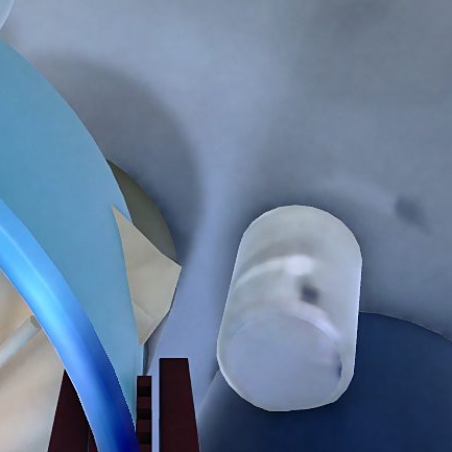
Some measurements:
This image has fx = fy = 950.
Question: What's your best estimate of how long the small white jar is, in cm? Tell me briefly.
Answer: Probably 6.6 cm.

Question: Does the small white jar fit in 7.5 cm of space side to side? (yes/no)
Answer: yes

